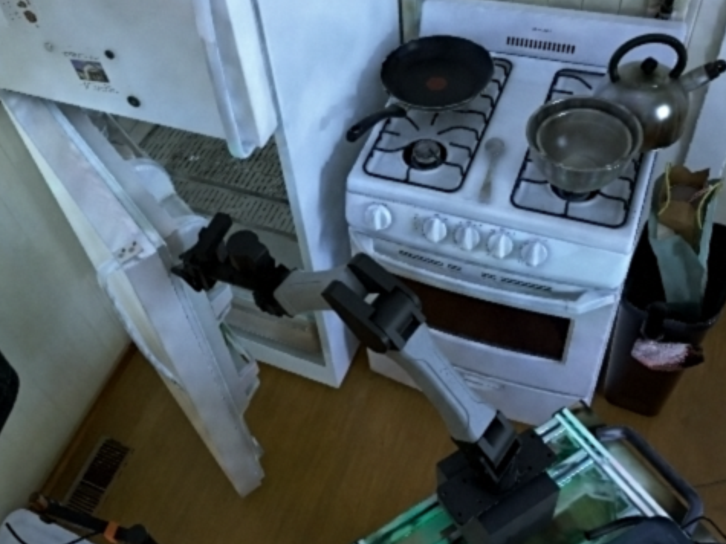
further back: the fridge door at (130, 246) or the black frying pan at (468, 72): the black frying pan
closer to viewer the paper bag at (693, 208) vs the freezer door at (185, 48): the freezer door
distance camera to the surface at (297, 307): 129 cm
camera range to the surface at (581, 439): 155 cm
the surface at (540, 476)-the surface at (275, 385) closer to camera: the surface at (540, 476)
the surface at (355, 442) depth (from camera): 240 cm
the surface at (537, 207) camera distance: 170 cm
